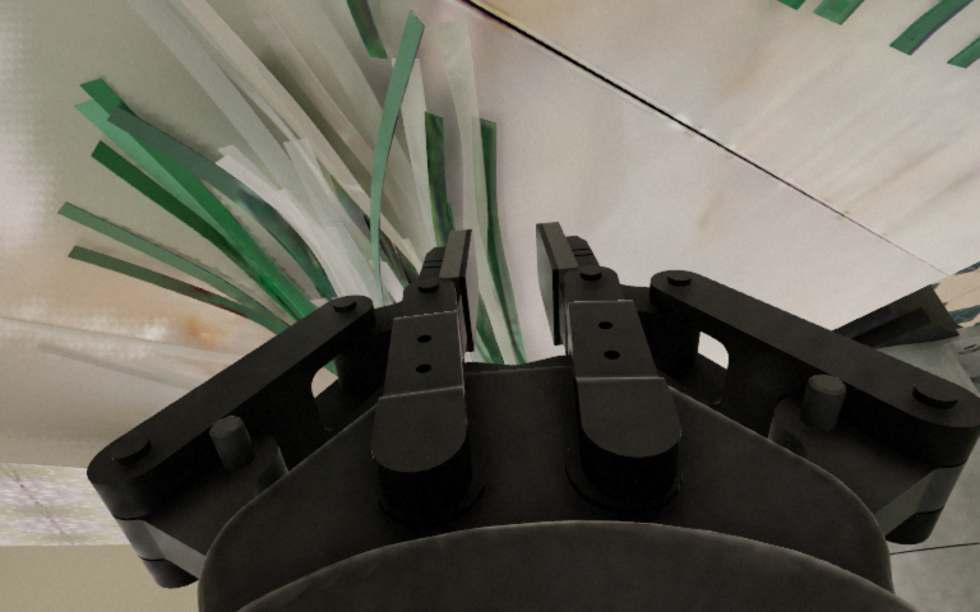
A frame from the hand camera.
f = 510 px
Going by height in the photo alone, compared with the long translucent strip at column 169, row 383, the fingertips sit higher.
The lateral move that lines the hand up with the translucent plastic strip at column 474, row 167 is 1.1 cm left.
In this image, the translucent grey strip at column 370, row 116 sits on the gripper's left.
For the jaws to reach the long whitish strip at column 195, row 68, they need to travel 10.6 cm left, 5.1 cm up and 5.1 cm forward.
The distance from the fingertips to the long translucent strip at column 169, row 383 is 33.7 cm.
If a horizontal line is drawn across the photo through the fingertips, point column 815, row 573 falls below it.
